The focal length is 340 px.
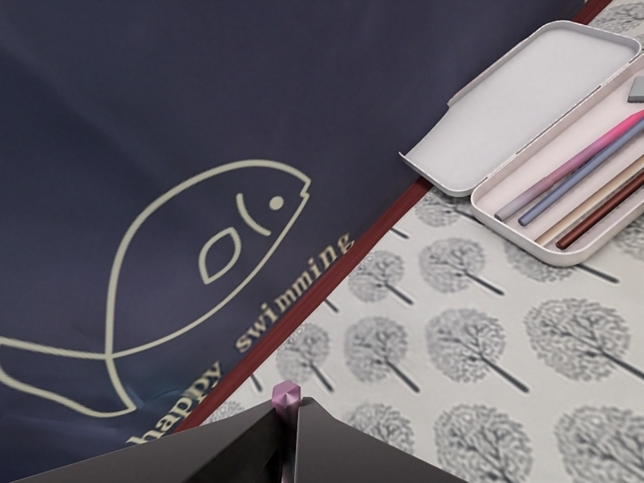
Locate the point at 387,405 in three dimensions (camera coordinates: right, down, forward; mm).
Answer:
(43, 110, 226)

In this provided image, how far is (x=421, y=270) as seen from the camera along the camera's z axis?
0.897ft

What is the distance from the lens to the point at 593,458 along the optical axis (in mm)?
170

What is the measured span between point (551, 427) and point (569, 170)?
18.1 centimetres

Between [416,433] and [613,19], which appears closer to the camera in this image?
[416,433]

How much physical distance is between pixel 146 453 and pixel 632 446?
22.6cm

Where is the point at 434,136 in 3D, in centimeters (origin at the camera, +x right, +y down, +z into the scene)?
(10.8, -10.1, 32.6)

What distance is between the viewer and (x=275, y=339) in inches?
11.75

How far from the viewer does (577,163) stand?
0.838 ft

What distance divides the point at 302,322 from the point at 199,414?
116 millimetres

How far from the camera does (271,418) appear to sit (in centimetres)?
7.3

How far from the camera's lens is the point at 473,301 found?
24.1 cm

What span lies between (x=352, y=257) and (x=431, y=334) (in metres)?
0.102

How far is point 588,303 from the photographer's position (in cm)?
20.9

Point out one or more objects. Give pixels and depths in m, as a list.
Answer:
- blue-grey pencil (633, 129): 0.246 m
- brown pencil (628, 170): 0.236 m
- reddish-brown pencil (561, 245): 0.227 m
- pink-purple stick (590, 154): 0.255 m

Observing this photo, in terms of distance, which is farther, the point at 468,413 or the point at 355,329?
the point at 355,329

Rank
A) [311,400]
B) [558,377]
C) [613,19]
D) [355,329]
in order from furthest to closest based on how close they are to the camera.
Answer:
[613,19] > [355,329] > [558,377] > [311,400]

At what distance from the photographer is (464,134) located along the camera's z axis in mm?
315
